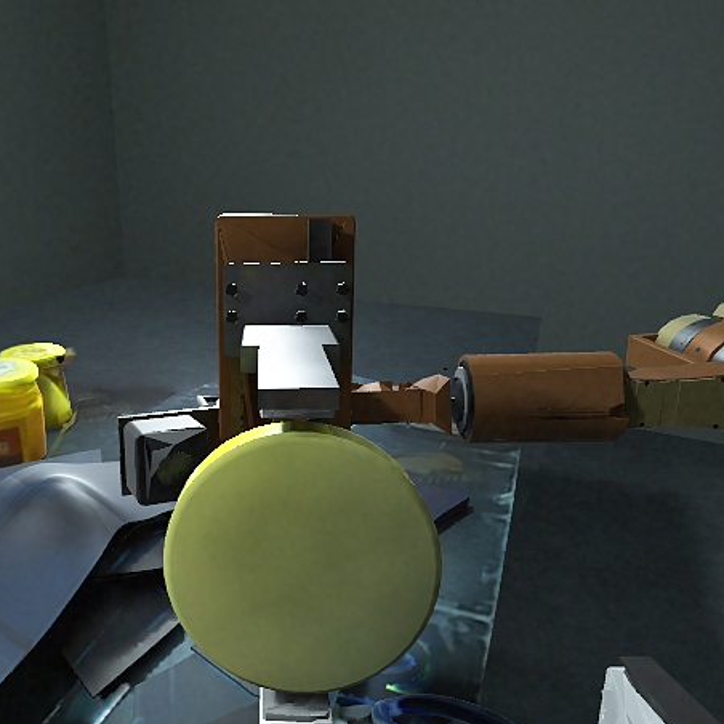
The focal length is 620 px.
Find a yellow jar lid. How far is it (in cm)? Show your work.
Pixel: (321, 564)
Opposite edges: (163, 557), (442, 557)
Size in the image = 442 - 163 = 279 px
Actual size: about 5.8 cm
Distance = focal length * actual size / size in the image = 620 * 5.8 / 279 = 12.9 cm
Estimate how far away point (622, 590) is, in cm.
156.9
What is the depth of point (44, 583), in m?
0.337
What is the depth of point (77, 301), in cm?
131.0
